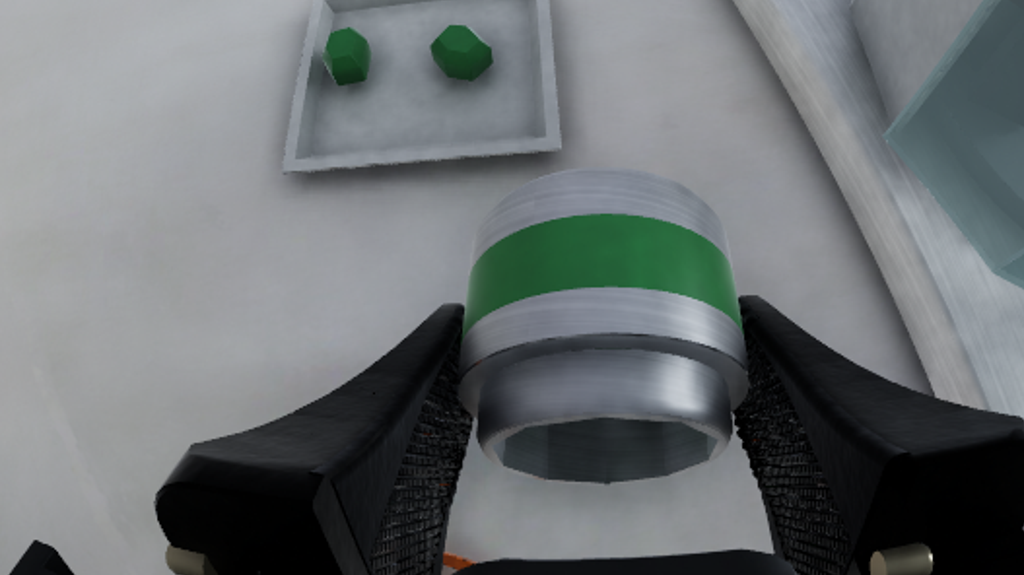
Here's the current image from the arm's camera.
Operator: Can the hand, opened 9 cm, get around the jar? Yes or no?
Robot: Yes
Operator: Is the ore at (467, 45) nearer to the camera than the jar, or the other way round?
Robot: jar
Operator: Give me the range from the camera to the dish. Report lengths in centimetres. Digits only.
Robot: 18.6
